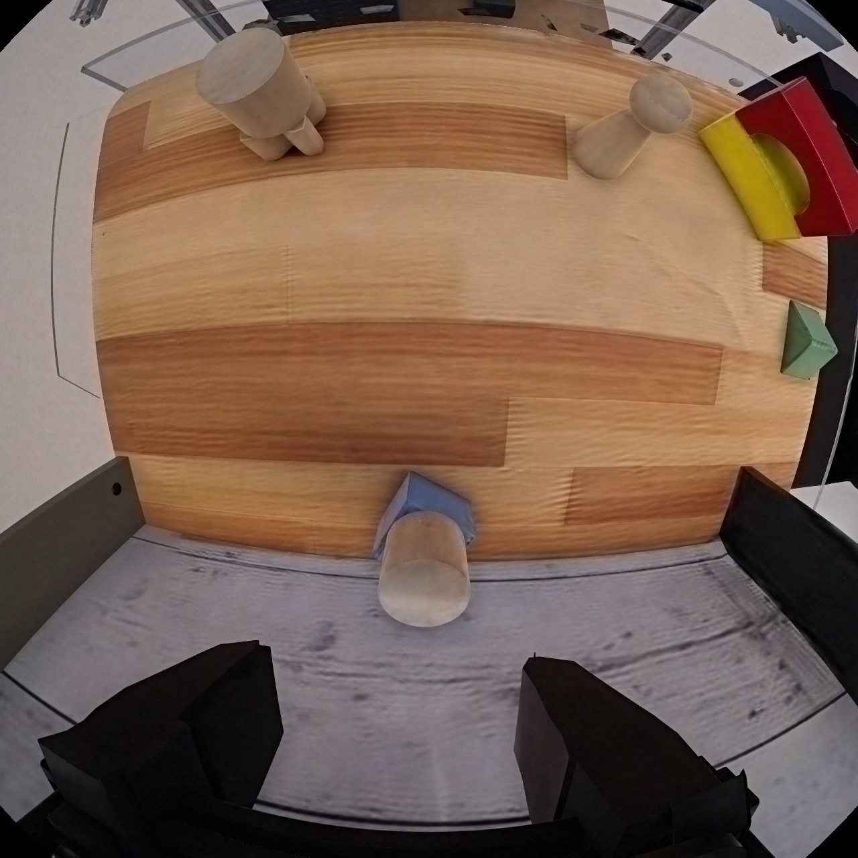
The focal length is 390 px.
<question>Please give the horizontal and the vertical move that line up the jaws with the green triangular prism near column 801, row 354. Answer in meters. Roughly is fine. Return JSON. Count right and down as positive.</question>
<answer>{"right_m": 0.19, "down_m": -0.10}</answer>
<question>Along the approach direction, how far is the cylinder near column 409, row 593 past the fingertips in meters? Roughly is fine. Return JSON.</question>
<answer>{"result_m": 0.04}</answer>
<question>Seen from my wrist camera, is the red arch near column 818, row 220 above or below my line, and how far in meters? Roughly is fine. Return JSON. Positive means down.</question>
<answer>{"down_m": -0.14}</answer>
<question>Gripper pointing at the cylinder near column 409, row 593 with under 0.025m of offset from its axis? Return JSON.</question>
<answer>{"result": true}</answer>
<question>Is the red arch near column 818, row 220 right of the gripper or left of it? Return JSON.</question>
<answer>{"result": "right"}</answer>
<question>How much do the fingers need to go left or right to get in line with the point at column 238, row 125 in meters? Roughly is fine. Return JSON. Positive means right.</question>
<answer>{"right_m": -0.05}</answer>
